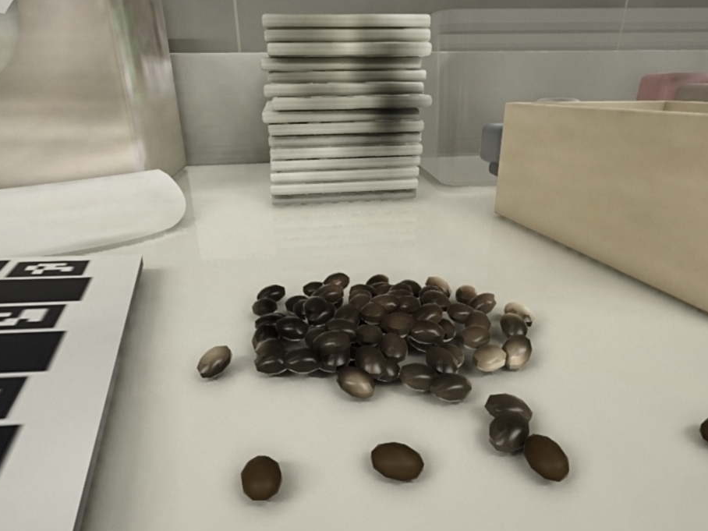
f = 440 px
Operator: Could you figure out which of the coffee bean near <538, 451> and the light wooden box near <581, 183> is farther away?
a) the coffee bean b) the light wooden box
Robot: b
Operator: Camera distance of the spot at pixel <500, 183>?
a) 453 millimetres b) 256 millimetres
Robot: b
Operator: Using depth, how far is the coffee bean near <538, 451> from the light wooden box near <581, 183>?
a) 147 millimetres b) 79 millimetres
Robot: a
